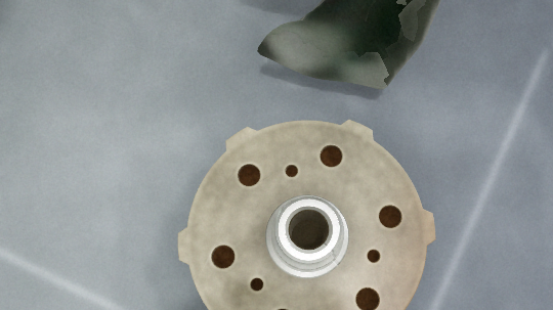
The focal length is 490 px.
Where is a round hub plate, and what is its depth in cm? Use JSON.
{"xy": [305, 192], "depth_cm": 20.0}
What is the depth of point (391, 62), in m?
0.207
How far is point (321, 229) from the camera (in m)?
0.197
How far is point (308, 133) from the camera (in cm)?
20.4
